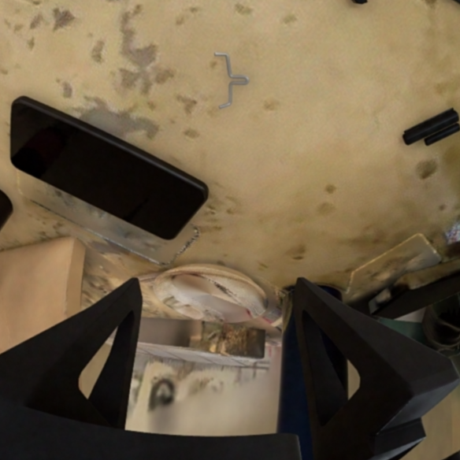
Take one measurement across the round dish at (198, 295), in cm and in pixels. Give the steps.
Real size ≈ 14.0 cm
Opposite edges: (153, 282), (268, 303)
Size in pixels = √((268 - 153)² + (303 - 282)²) = 117 px
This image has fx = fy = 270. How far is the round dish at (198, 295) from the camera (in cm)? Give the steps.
Depth = focal length × real size / size in pixels = 270 × 14.0 / 117 = 32.3 cm
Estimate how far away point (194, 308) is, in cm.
37.2
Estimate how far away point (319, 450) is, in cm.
7.4
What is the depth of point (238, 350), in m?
0.386
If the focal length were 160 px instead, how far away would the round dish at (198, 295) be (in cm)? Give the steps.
Depth = focal length × real size / size in pixels = 160 × 14.0 / 117 = 19.1 cm
